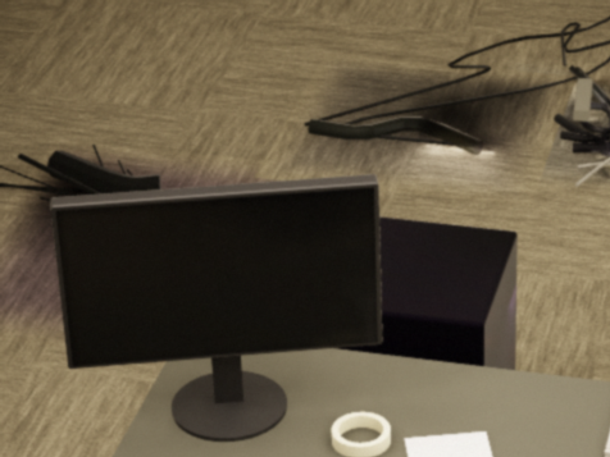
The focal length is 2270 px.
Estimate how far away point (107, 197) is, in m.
3.659
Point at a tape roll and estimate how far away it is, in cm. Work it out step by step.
Pixel: (378, 423)
Endpoints: (332, 435), (390, 435)
Apparent size = 390 - 332 = 58 px
Real size ≈ 9.9 cm
Distance = focal length * real size / apparent size = 2270 * 9.9 / 58 = 387.5 cm
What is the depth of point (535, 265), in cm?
529.7
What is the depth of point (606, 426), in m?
3.867
